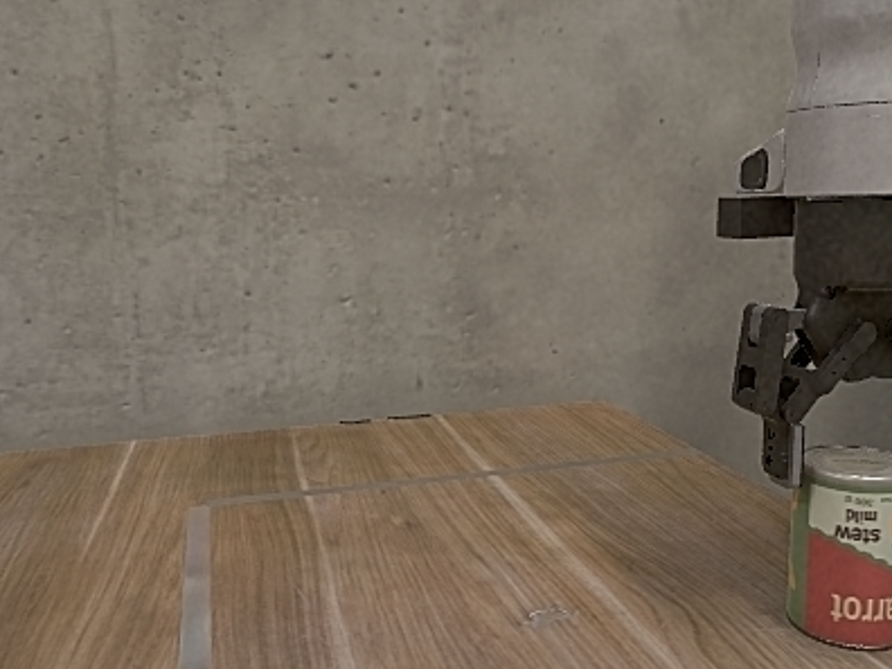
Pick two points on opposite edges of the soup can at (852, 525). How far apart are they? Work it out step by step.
Physical size ~ 11.7 cm
Edges: (845, 648), (857, 446)
Size in pixels = sqrt((857 - 845)**2 + (648 - 446)**2) = 202 px
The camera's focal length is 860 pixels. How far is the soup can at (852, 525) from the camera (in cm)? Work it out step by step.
Depth = focal length * physical size / size in pixels = 860 * 11.7 / 202 = 49.8 cm
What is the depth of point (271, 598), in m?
0.572
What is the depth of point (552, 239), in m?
1.030
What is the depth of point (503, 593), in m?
0.569
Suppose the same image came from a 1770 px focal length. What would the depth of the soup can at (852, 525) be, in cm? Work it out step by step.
Depth = focal length * physical size / size in pixels = 1770 * 11.7 / 202 = 102.5 cm
